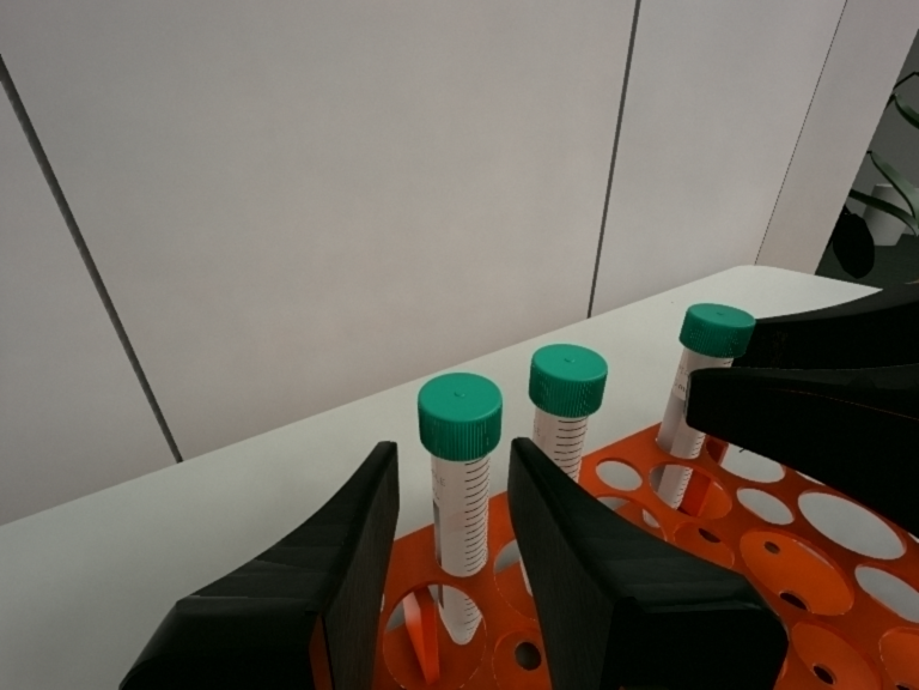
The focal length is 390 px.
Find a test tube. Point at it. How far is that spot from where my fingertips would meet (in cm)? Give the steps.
Where the fingertips would meet: at (454, 464), depth: about 12.1 cm
Test tube: at (462, 531), depth: about 11.4 cm
Forward = object depth - fingertip depth = 11.4 - 12.1 = -0.7 cm
Right of the fingertips: about 0.2 cm
Down from the fingertips: about 1.7 cm
Straight-line distance = sqrt(forward^2 + right^2 + down^2) = sqrt((-0.7)^2 + 0.2^2 + 1.7^2) = 1.8 cm
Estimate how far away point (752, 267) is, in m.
0.599
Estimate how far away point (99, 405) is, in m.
0.240
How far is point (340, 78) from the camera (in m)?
0.239
